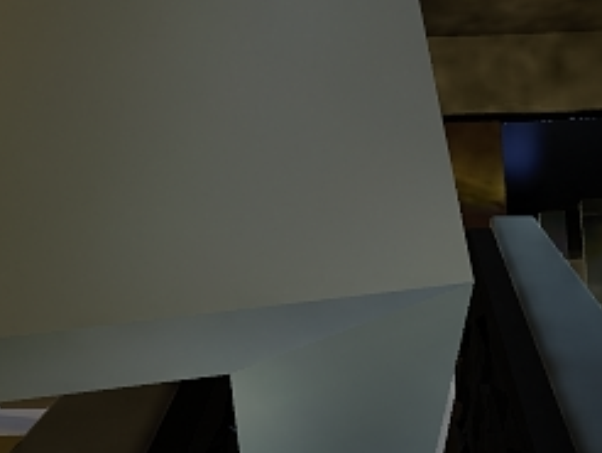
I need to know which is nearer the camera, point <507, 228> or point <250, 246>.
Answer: point <250, 246>
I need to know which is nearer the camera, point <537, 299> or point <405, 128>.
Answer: point <405, 128>
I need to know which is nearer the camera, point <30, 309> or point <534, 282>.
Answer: point <30, 309>
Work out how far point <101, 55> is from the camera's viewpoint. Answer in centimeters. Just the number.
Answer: 2.5
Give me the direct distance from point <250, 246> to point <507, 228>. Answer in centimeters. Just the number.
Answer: 6.5
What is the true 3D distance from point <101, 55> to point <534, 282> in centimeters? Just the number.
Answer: 5.1
